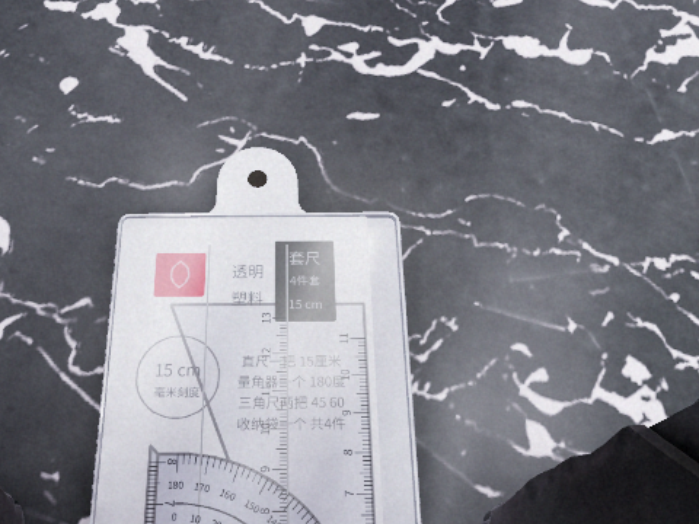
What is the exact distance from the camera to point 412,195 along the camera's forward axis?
6.75 inches

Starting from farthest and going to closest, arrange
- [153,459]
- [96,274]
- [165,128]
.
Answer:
[165,128]
[96,274]
[153,459]

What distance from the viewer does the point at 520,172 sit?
178 millimetres

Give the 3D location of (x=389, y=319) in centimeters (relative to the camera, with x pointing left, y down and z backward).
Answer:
(-1.0, 1.6, -15.1)

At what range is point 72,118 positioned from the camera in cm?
17.1

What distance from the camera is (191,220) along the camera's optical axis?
0.514ft

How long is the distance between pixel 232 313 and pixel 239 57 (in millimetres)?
90

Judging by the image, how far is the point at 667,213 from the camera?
0.581 ft

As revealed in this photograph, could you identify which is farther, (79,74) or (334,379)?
(79,74)

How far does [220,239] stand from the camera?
15.5 centimetres

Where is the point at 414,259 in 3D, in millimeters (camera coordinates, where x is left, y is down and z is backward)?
(-18, 0, -163)

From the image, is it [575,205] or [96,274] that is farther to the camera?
[575,205]

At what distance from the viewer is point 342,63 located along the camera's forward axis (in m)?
0.189

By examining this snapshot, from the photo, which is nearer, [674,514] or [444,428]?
[674,514]

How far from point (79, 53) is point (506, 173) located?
14.3 cm

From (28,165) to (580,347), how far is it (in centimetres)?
17.1

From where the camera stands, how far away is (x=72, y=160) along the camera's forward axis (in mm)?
165

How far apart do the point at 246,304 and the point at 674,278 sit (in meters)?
0.123

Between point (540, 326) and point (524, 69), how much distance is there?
0.289 ft

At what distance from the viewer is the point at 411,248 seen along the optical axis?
0.539 ft

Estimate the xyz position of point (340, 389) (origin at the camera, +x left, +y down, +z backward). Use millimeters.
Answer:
(3, 34, -141)

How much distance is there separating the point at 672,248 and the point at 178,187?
147mm

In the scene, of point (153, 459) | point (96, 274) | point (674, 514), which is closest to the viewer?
point (674, 514)
